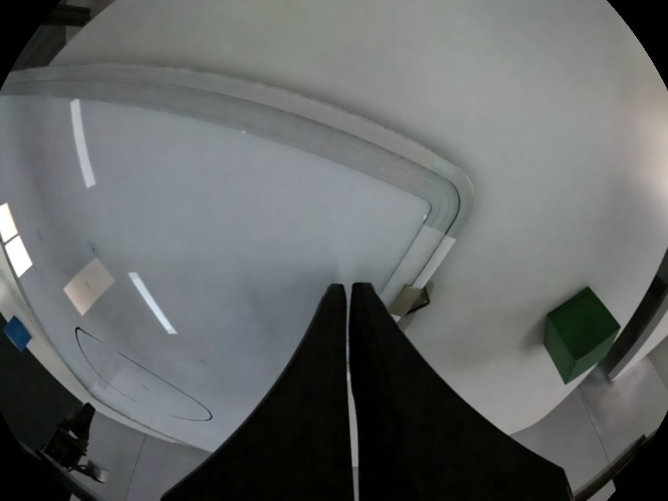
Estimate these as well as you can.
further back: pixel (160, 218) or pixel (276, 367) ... Pixel (276, 367).
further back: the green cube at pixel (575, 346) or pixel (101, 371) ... Pixel (101, 371).
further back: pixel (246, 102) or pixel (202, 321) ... Pixel (202, 321).
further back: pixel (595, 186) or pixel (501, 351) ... Pixel (501, 351).
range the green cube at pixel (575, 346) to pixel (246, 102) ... 9.3 in.
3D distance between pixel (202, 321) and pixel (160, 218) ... 2.5 in.
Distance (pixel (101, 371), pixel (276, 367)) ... 10.2 in.
